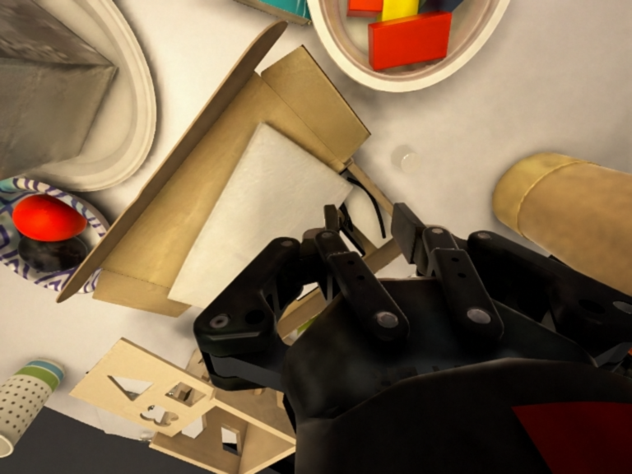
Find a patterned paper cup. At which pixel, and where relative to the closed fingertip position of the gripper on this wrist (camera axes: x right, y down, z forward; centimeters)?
[43,379], offset (-48.0, 24.8, 27.7)

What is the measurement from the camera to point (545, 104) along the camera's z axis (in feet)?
0.946

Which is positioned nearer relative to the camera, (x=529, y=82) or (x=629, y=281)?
(x=629, y=281)

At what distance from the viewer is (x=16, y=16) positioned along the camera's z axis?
0.683 ft

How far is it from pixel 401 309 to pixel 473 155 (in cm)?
30.0

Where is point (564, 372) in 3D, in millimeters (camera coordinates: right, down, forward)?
(35, 19, 38)

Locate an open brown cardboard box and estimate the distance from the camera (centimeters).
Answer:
(321, 127), 23.7 centimeters

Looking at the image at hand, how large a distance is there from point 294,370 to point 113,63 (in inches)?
13.40

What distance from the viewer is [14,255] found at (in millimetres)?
337

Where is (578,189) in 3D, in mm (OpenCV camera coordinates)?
(231, -42, 238)

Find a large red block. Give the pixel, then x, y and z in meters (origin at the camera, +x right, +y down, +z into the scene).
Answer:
(394, 48), at (0.063, -0.152, 0.218)

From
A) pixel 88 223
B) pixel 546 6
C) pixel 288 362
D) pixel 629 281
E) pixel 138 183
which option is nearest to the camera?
pixel 288 362

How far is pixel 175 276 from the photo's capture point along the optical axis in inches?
12.30

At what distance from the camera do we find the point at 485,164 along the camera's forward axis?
31.8cm

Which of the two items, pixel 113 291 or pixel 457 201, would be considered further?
pixel 457 201

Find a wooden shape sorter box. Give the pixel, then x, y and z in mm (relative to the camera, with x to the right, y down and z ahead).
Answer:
(234, 409), at (-91, 192, 301)

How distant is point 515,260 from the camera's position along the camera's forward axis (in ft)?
0.344

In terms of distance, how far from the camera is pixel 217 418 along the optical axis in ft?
1.348

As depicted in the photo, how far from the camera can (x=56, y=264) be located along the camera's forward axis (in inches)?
12.60

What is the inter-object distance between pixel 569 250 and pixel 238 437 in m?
0.489

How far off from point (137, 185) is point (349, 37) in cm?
28.8
